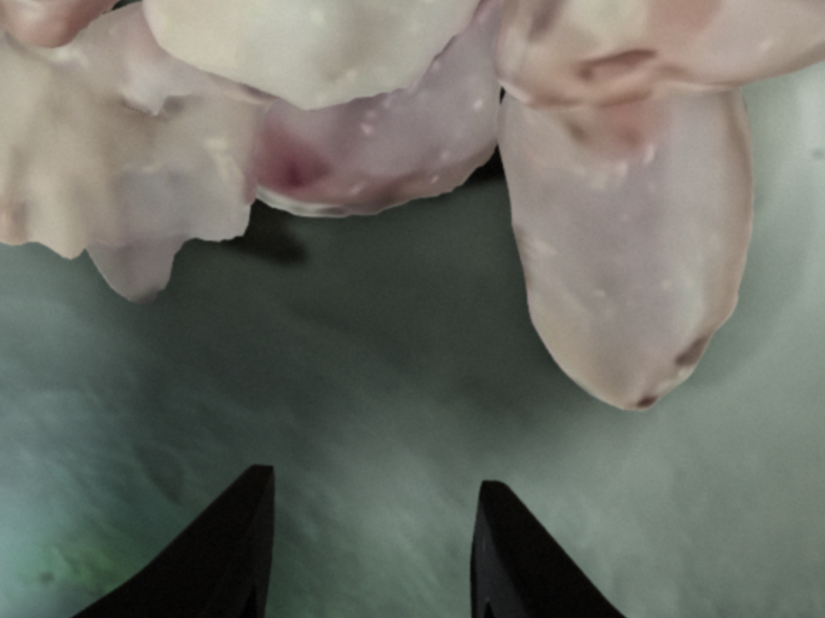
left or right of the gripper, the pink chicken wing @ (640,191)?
Right.

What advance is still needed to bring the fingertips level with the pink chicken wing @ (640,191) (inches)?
Around 3.1in.

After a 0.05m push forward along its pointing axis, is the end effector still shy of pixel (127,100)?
Yes.

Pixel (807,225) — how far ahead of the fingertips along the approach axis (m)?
Around 0.093m.

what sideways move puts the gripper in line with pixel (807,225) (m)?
Right: 0.092m.

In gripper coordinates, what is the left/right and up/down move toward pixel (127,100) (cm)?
Left: 5.8cm, up: 2.7cm.

